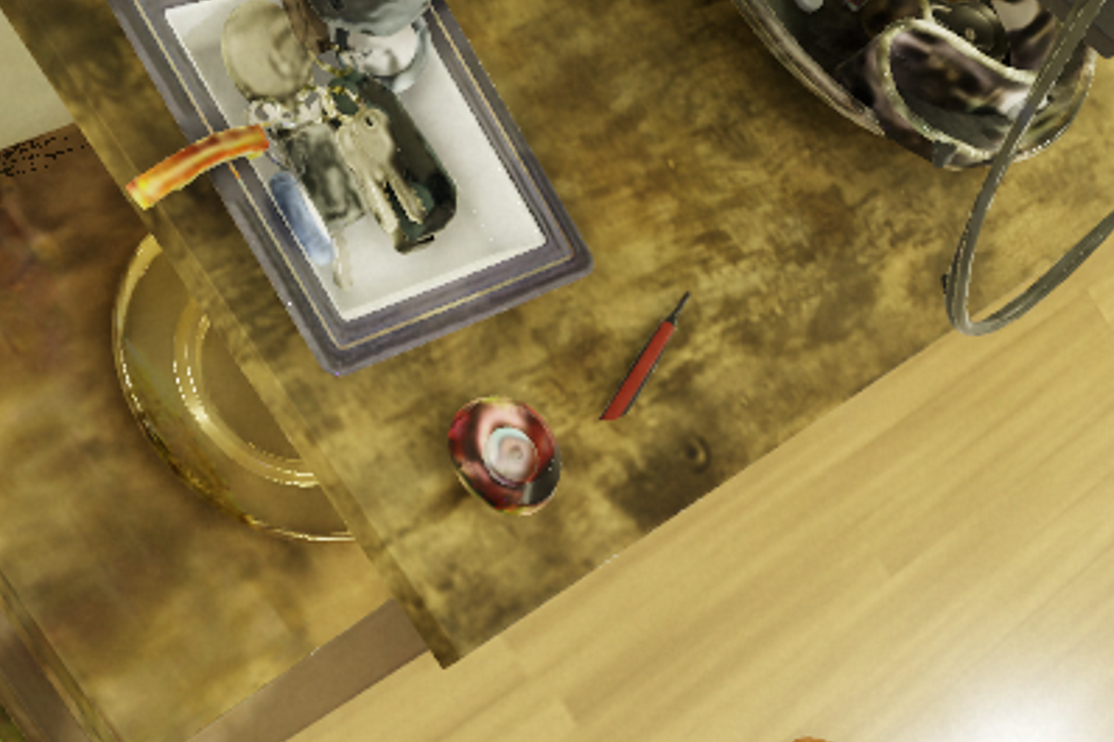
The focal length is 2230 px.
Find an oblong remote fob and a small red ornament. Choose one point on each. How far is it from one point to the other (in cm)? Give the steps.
Oblong remote fob: pixel (424, 177), depth ≈ 85.7 cm
Small red ornament: pixel (516, 471), depth ≈ 82.7 cm
Gap across the image ≈ 12.2 cm
Depth gap = 85.7 - 82.7 = 3.0 cm
Distance = √(gap across the image² + depth gap²) = √(12.2² + 3.0²) = 12.6 cm
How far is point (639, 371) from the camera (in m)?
0.908
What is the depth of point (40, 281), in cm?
115.0
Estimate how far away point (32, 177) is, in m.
1.166
